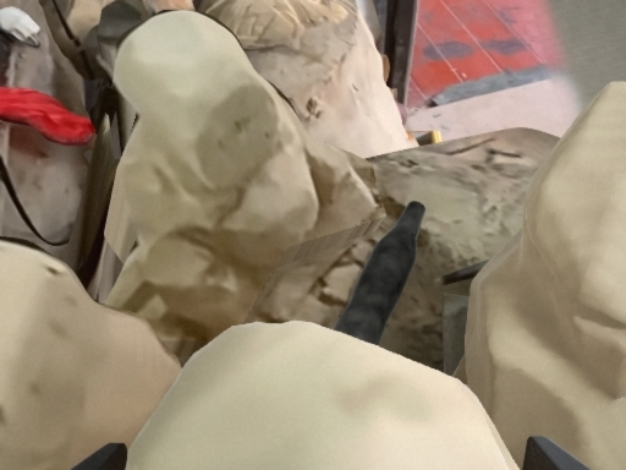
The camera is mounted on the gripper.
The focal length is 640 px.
the point at x=71, y=339 observed depth (centimetres): 20.9
larger camera distance the point at x=45, y=451 or the white plug located at x=21, y=28: white plug located at x=21, y=28
which nearer the point at x=499, y=283 vs the point at x=272, y=52: point at x=499, y=283
the point at x=184, y=152 observed depth (centimetres): 27.6
camera range to the point at x=490, y=398 (centimetres): 19.0
